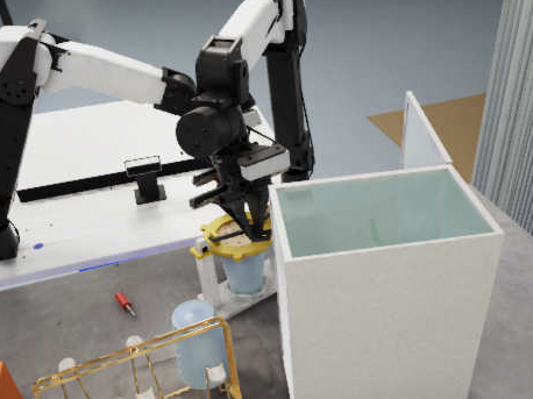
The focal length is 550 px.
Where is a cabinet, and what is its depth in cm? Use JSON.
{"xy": [390, 348], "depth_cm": 64.7}
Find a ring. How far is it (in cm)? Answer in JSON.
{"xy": [214, 240], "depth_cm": 85.2}
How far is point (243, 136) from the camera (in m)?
0.776
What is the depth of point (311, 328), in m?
0.607
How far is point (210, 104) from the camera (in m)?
0.721
